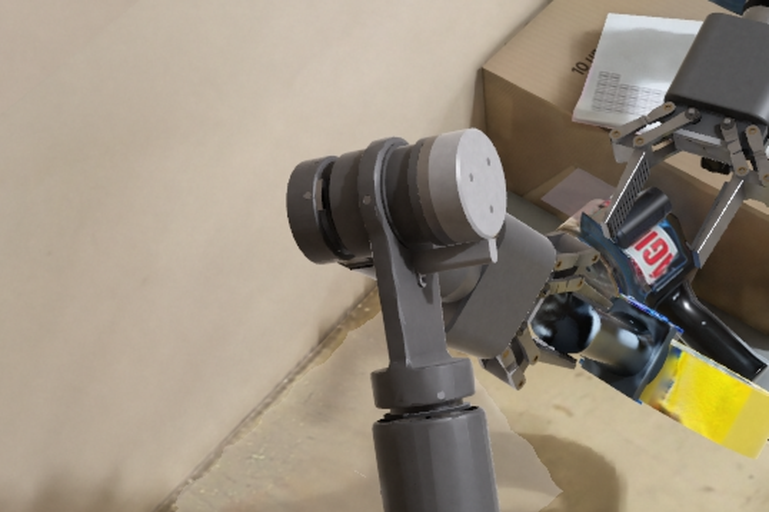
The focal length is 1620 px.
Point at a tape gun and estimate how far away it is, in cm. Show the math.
Position in the image: (635, 342)
Edge pixels: (636, 401), (681, 329)
Size in the image = sqrt((681 - 636)^2 + (401 - 329)^2) = 85 px
Actual size: about 6.2 cm
Distance = focal length * actual size / size in the image = 1620 * 6.2 / 85 = 118.2 cm
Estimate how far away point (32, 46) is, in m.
1.072
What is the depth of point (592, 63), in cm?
152.6
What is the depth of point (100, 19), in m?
1.112
